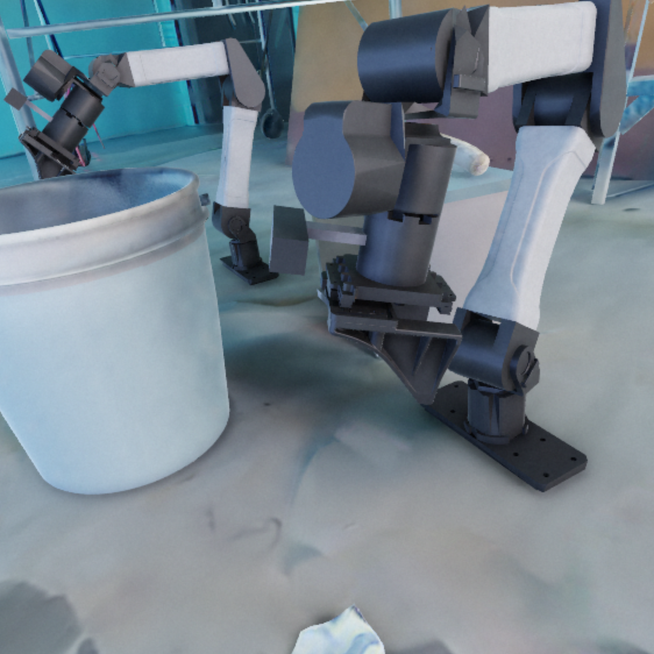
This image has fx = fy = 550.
Query: Estimate the distance from the camera to the spot at (x=54, y=82). (in centimetres) Reply in plain English.
Result: Its depth is about 93.9 cm.
Query: Which is nearest the camera out of the spot at (x=237, y=77) and the spot at (x=424, y=332)? Reply in plain English.
Result: The spot at (x=424, y=332), by the look of it.
Query: Taking depth into account, what's the distance between the spot at (x=237, y=77) and the spot at (x=505, y=431)? (in centimetres) Reply in plain English.
Result: Somewhere around 83.8 cm.
